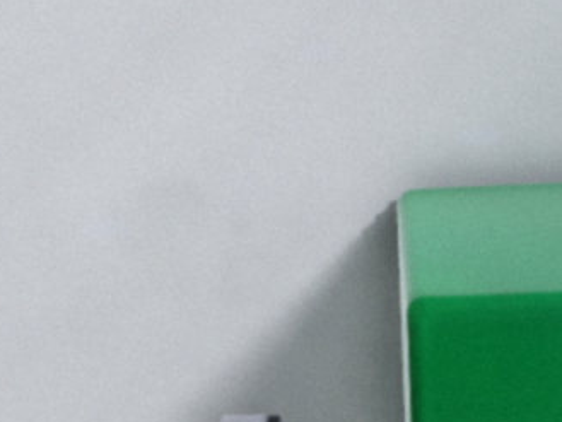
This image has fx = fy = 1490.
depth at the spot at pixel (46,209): 199mm
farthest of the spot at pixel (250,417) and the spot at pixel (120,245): the spot at pixel (120,245)
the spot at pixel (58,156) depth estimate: 197mm
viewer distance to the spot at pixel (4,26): 193mm
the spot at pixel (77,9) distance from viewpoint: 192mm
